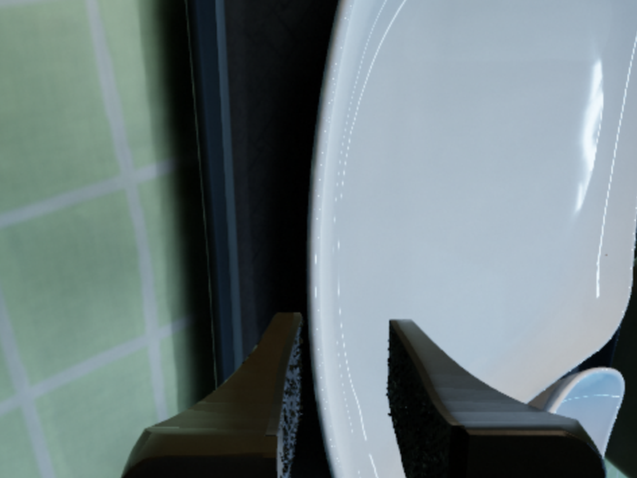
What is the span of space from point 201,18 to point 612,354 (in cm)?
37.7

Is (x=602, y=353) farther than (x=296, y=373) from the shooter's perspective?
Yes

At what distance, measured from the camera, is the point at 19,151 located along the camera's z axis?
16.0 centimetres

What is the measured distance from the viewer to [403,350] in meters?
0.154

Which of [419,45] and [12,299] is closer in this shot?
[12,299]

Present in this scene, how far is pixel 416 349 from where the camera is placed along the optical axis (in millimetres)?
152

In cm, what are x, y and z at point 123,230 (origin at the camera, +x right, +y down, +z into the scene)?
(-5.2, -0.2, 18.5)

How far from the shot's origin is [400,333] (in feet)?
0.531

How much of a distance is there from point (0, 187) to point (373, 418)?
0.555ft

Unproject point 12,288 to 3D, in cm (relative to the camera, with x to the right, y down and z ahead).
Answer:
(-7.3, 1.2, 16.9)

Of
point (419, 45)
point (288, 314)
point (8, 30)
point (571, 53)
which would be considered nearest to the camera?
point (8, 30)

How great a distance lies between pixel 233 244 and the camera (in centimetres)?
20.2

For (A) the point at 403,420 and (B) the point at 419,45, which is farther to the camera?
(B) the point at 419,45

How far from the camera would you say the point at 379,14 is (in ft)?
0.680

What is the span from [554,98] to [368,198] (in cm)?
12.1

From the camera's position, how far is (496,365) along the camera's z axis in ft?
1.121

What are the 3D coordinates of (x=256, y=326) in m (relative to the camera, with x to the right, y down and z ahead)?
(-0.020, 0.028, 0.227)

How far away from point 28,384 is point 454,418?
0.117 meters

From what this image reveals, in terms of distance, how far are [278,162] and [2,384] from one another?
9.6 centimetres

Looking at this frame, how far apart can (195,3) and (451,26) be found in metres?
0.109

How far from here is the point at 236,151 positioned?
199 mm

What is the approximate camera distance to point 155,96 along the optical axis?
0.590 ft

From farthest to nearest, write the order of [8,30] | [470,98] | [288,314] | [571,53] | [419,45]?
[571,53]
[470,98]
[419,45]
[288,314]
[8,30]
